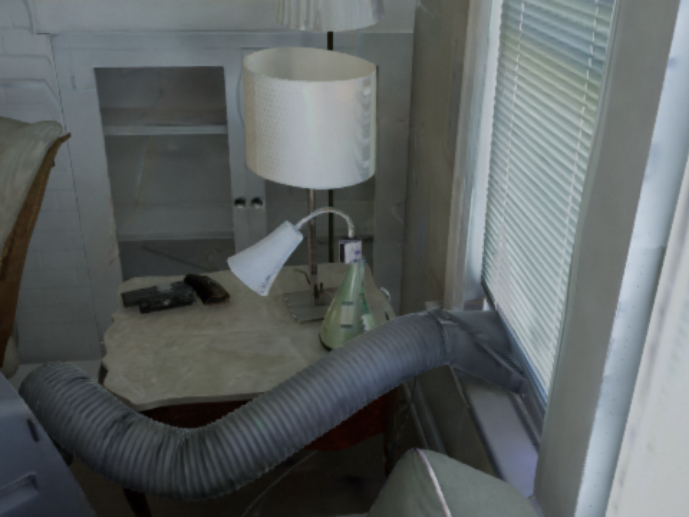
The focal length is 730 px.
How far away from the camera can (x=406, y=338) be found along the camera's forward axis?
4.964ft

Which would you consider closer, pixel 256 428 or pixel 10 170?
pixel 256 428

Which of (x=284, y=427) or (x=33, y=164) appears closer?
(x=284, y=427)

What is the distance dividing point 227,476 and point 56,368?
1.404 feet

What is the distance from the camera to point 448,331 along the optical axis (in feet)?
5.126

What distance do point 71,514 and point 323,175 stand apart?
0.797 metres

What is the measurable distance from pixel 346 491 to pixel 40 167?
3.901 ft

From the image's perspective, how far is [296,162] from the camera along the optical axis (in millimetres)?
1525

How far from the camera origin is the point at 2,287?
1.710 metres

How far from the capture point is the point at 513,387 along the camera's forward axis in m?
1.550

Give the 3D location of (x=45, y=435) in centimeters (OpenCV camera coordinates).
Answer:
(-48.9, 29.0, 121.0)

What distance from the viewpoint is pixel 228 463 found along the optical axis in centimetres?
132.4

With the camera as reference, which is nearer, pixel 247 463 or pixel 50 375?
pixel 247 463

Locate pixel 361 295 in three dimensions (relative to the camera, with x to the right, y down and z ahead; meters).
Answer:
(0.037, 0.082, 1.645)

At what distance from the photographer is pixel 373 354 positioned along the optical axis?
1.469 metres

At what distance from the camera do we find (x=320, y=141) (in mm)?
1498

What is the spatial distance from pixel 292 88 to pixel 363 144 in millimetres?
200
